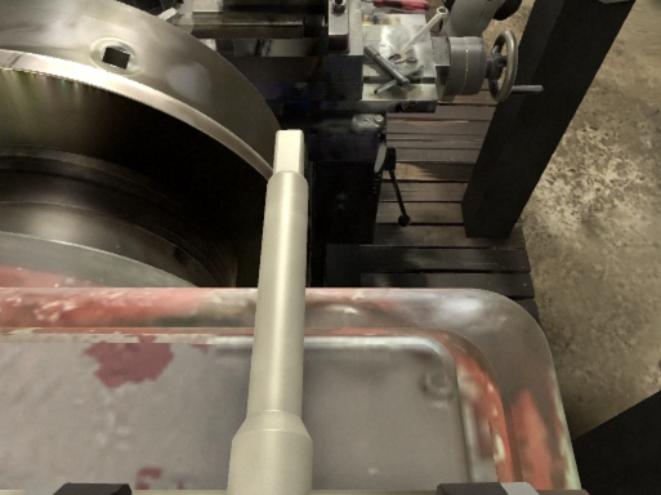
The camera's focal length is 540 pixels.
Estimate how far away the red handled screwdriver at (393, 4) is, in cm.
100.4
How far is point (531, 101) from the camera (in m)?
1.274
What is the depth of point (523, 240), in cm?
177.7
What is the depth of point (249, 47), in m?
0.766
